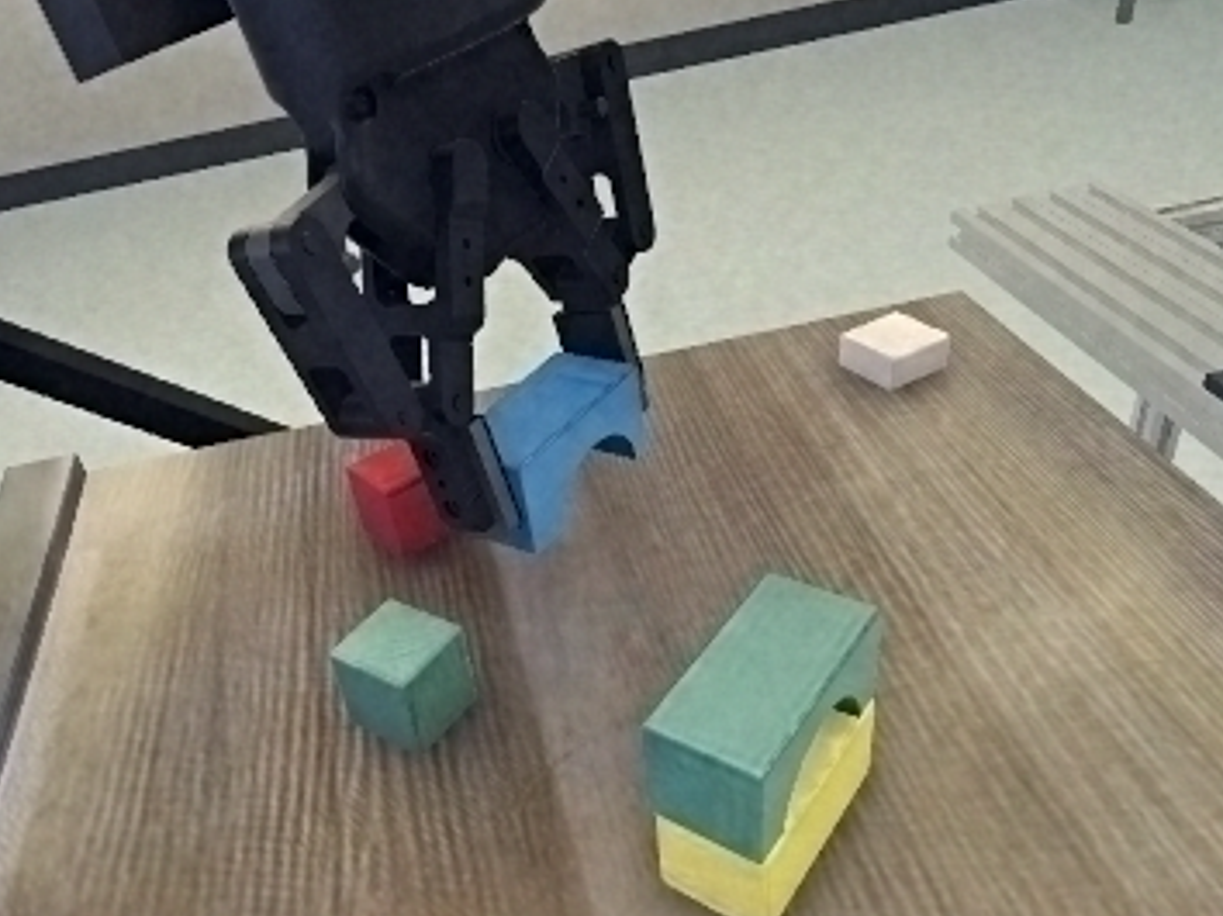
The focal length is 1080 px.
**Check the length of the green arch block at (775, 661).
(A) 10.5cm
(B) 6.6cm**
B

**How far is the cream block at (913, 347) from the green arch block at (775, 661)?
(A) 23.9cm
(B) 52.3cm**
A

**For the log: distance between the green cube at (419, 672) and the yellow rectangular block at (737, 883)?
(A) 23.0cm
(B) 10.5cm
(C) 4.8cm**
B

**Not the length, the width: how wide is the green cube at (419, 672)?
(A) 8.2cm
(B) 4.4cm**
B

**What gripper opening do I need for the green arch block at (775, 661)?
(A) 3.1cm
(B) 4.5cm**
A

